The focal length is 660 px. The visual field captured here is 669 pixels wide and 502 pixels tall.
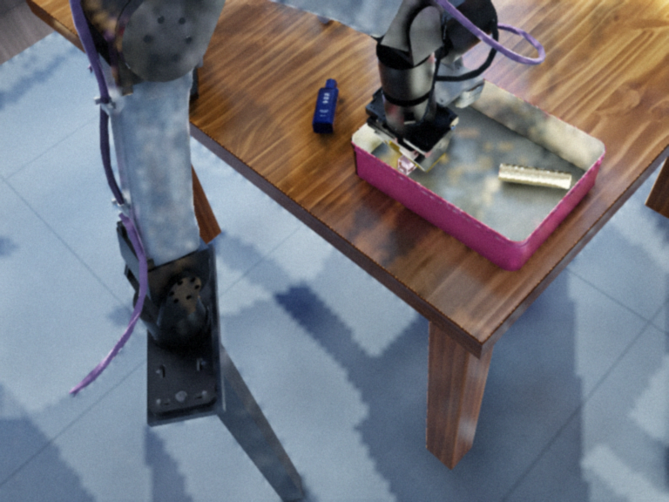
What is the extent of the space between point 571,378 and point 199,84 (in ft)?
3.279

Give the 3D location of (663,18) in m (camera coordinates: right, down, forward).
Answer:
(0.467, -0.330, 0.932)

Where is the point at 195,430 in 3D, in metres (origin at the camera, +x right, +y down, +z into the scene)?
(-0.308, 0.399, 1.454)

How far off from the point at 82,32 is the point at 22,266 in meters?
1.507

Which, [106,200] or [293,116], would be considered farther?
[106,200]

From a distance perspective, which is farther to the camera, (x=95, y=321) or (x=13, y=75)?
(x=13, y=75)

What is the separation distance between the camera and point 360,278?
1.623 meters

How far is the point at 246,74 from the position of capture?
96.3cm

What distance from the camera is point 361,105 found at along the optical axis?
90.3cm

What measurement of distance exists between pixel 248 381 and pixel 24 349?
22.85 inches

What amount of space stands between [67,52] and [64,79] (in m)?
0.137

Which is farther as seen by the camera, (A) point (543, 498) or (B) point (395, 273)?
(A) point (543, 498)

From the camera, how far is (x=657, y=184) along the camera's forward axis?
61.84 inches

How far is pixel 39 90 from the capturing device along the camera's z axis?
2151 mm

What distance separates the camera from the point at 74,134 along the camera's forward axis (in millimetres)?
2017

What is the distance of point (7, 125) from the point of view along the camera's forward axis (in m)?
2.072

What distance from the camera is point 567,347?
146.7 cm
